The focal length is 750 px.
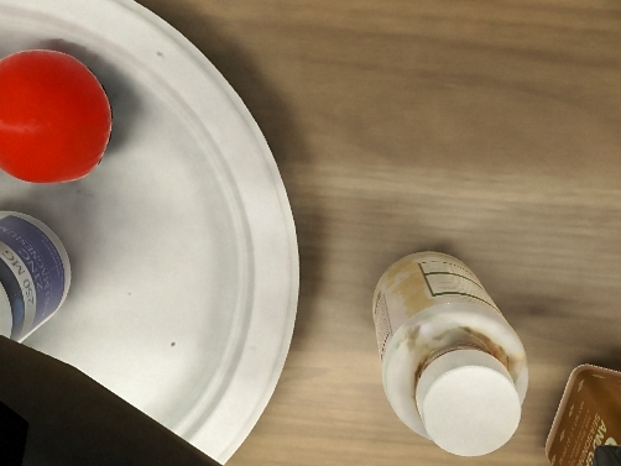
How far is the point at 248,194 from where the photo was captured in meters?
0.262

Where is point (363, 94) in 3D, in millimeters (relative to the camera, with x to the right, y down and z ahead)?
(19, -50, 274)

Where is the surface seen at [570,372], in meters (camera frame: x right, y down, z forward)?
(0.103, 0.055, 0.294)

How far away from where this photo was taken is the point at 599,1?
0.265 meters

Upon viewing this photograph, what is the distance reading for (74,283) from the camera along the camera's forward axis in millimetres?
291

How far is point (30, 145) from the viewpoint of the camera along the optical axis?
0.778ft

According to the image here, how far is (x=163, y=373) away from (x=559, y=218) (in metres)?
0.164

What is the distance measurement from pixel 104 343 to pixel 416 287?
129 millimetres

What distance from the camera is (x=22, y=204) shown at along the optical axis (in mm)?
285

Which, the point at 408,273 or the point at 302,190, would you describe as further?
the point at 302,190

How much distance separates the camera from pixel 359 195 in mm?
282

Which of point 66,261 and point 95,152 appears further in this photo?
point 66,261

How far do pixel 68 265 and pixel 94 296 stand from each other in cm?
1.6

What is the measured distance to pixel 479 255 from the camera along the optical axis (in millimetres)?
285

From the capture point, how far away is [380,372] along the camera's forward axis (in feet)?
0.973

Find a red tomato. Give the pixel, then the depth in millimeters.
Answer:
(19, 94), 234 millimeters

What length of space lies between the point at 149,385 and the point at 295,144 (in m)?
0.112

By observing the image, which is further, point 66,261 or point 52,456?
point 66,261
